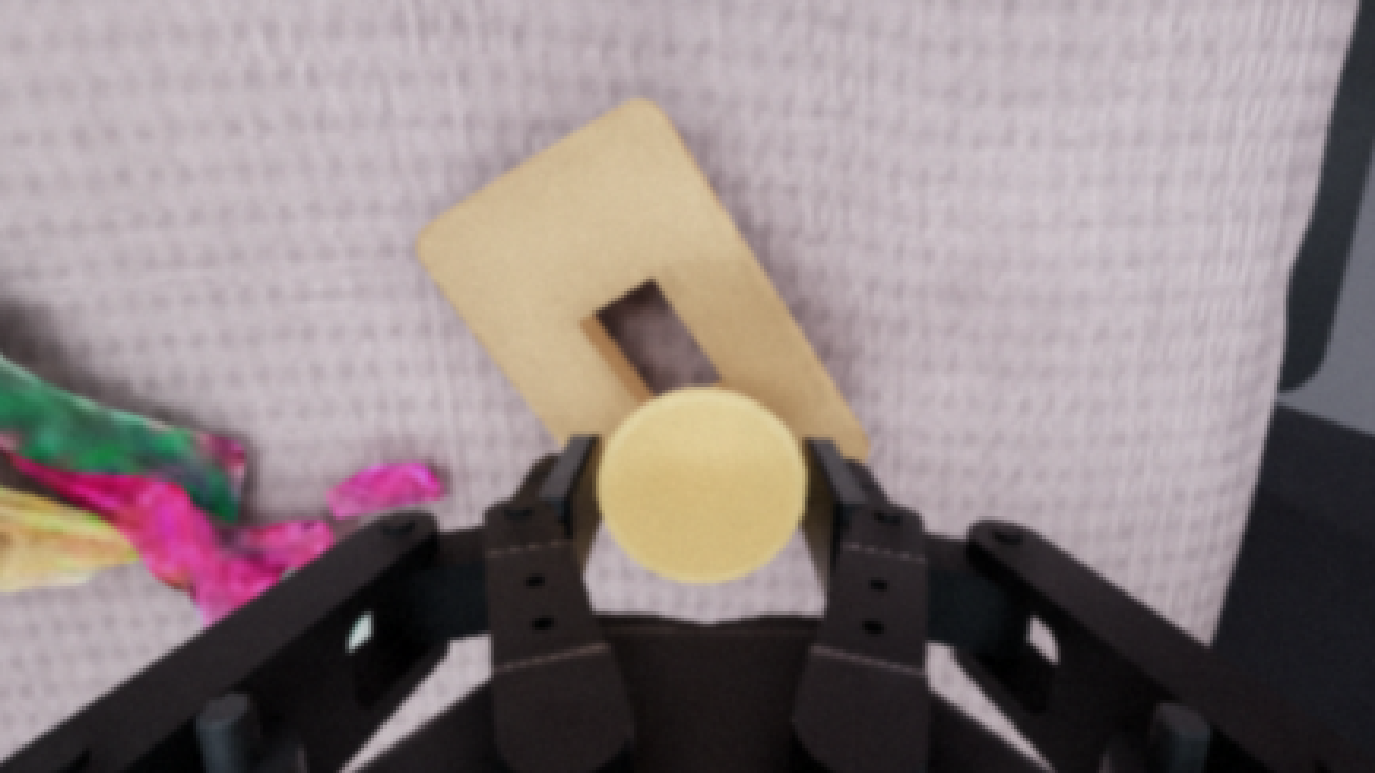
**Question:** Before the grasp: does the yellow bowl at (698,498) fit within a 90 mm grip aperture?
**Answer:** yes

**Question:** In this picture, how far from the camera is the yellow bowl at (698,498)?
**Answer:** 169 mm

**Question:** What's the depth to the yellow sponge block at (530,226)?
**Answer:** 158 mm

